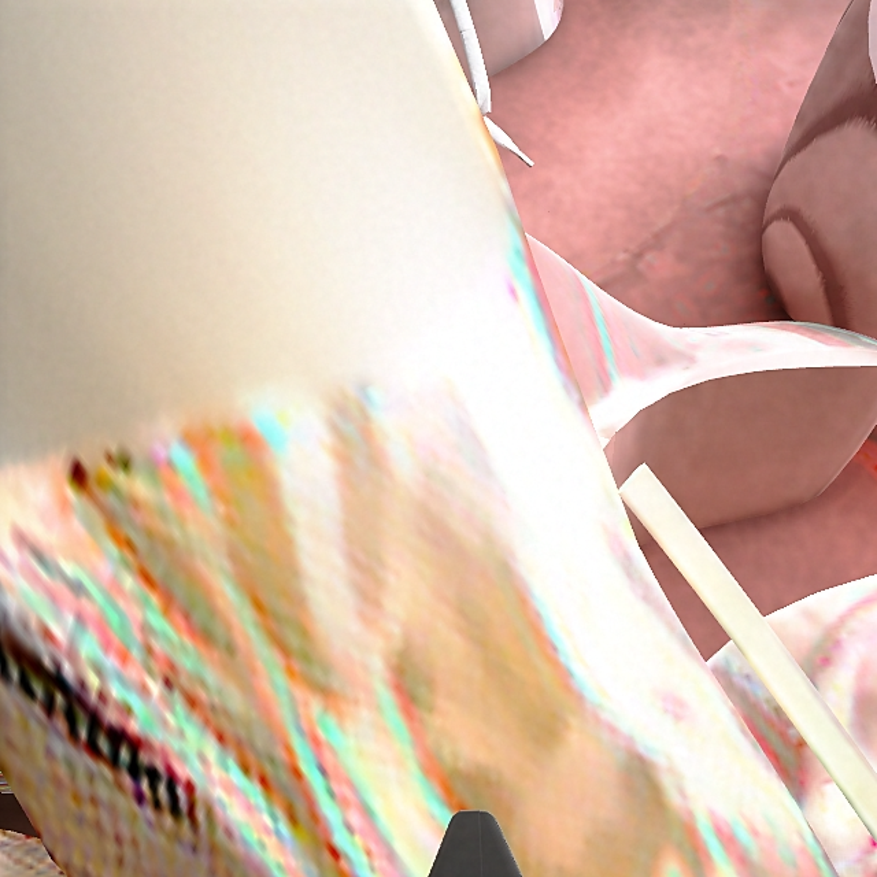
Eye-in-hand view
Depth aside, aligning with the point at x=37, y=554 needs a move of 0.06 m to the left and 0.03 m up.
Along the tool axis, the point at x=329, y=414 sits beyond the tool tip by 0.03 m.
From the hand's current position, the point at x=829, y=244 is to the right.
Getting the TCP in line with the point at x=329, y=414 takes 0.02 m to the left and 0.05 m up.
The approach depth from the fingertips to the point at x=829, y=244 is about 0.24 m.
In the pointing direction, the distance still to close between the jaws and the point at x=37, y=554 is 0.02 m.
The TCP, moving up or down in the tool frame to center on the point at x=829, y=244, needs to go 0.04 m up.
